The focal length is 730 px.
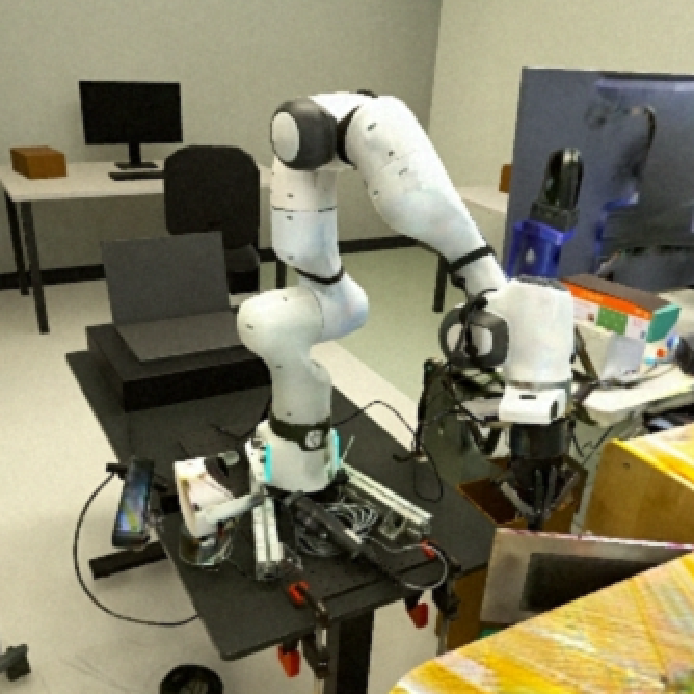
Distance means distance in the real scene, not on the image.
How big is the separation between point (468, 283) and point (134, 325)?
1149mm

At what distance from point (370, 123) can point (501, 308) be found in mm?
315

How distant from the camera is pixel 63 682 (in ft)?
6.106

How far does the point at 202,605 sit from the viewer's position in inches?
45.91

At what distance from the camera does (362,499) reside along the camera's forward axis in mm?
1419

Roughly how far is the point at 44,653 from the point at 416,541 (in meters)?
1.231

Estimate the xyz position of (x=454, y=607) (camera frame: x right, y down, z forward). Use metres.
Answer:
(0.190, 0.462, 1.270)

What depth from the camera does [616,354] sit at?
2.004m

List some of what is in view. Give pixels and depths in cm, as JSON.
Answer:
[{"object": "laptop", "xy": [190, 296], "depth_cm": 205.1}]

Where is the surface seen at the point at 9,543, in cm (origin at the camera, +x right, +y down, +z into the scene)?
(-110.5, 64.2, 235.6)

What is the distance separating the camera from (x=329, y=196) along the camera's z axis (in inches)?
47.89

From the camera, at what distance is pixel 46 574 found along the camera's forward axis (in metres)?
2.232

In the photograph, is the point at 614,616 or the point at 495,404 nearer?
the point at 614,616

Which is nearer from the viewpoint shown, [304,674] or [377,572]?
[377,572]

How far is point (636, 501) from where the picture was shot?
43.70 inches

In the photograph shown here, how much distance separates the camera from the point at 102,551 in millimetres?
2346

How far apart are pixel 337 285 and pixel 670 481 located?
2.009ft

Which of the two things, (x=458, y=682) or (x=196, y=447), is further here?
(x=196, y=447)
